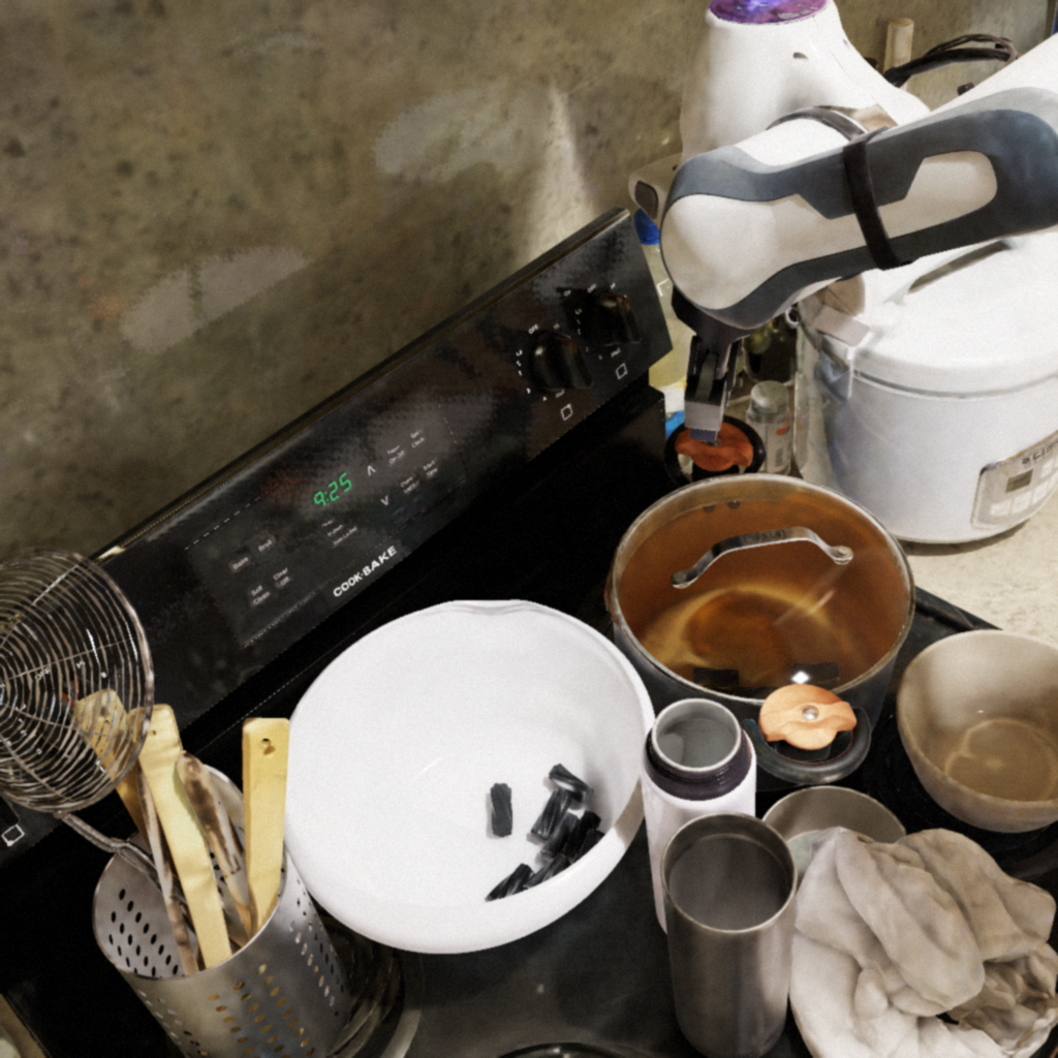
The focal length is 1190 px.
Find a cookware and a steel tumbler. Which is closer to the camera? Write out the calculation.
Cookware: pixel (798, 603), depth ≈ 86.5 cm
Steel tumbler: pixel (714, 862), depth ≈ 75.4 cm
Depths: 75.4 < 86.5
Closer to the camera: steel tumbler
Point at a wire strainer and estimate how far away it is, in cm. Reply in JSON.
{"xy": [148, 667], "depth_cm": 68.8}
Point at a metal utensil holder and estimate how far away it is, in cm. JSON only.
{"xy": [278, 947], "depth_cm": 71.7}
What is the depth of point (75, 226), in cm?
78.3
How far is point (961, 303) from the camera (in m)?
1.03
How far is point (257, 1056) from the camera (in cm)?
76.2
